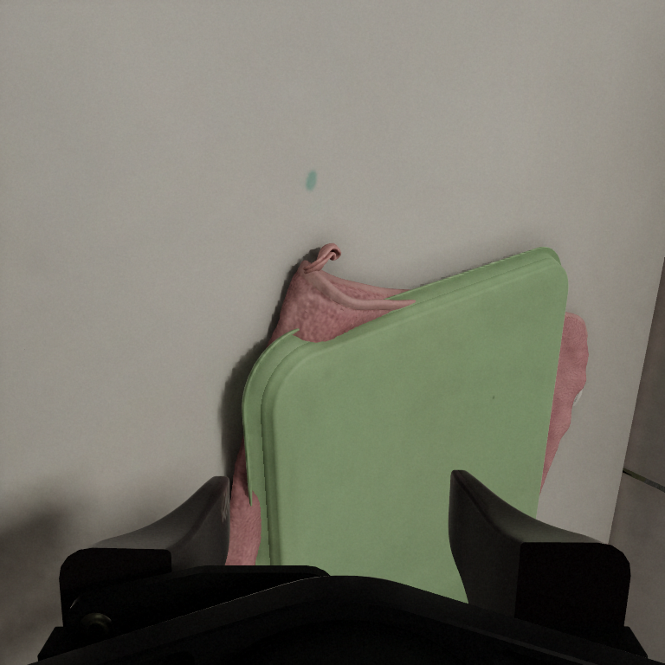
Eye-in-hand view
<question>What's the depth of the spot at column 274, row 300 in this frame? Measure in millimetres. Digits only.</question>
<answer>315</answer>
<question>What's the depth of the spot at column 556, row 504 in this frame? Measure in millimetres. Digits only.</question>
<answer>600</answer>
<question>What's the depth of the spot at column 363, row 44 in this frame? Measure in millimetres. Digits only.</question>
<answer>304</answer>
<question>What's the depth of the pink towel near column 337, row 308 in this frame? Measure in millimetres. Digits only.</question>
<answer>306</answer>
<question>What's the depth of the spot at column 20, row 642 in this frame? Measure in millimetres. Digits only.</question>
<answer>282</answer>
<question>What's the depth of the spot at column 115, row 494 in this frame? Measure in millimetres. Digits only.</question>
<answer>291</answer>
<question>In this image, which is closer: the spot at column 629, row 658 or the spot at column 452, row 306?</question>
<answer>spot at column 629, row 658</answer>
